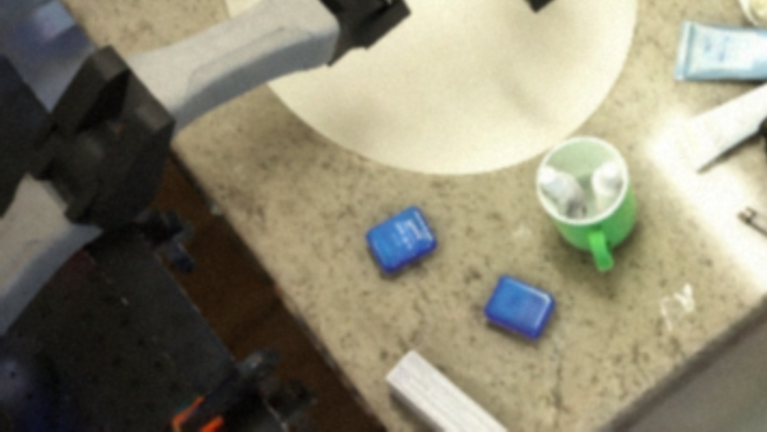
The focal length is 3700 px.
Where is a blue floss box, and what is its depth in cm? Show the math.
Position in the image: (510, 306)
Opposite edges: (492, 295), (549, 320)
Size in the image = sqrt((549 - 492)^2 + (320 - 295)^2) = 62 px
Physical size: about 5.3 cm
Distance = focal length * physical size / size in the image = 3700 * 5.3 / 62 = 316.3 cm
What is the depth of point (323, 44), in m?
3.05
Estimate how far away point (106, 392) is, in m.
3.19
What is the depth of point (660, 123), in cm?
315.5
